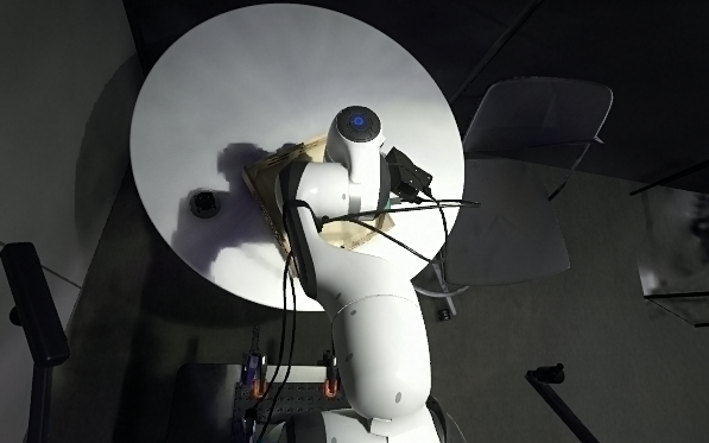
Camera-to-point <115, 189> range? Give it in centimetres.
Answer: 202 cm
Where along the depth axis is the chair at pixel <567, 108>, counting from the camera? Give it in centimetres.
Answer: 142 cm
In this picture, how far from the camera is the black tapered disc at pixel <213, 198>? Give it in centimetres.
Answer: 107 cm
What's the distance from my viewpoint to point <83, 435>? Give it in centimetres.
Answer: 176 cm
